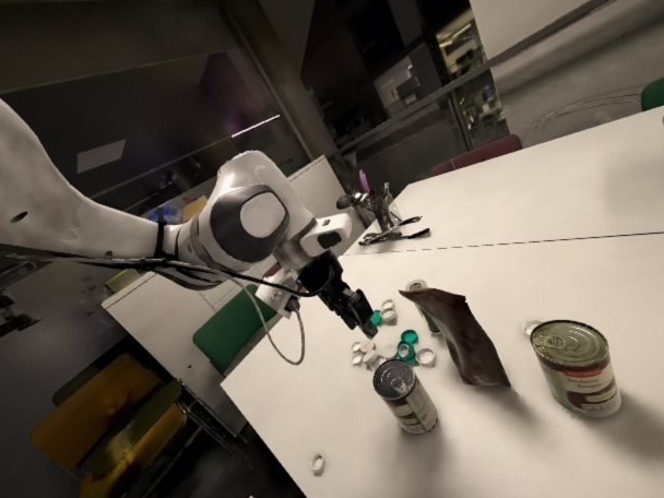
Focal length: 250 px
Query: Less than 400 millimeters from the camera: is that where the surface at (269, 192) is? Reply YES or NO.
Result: YES
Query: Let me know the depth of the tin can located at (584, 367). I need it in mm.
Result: ~337 millimeters
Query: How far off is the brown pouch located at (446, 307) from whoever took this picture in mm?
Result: ~417 millimeters
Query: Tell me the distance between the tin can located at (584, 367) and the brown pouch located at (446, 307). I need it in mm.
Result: ~161 millimeters
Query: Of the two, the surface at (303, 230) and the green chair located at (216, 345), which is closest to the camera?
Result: the surface at (303, 230)
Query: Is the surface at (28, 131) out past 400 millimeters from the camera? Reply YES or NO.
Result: NO
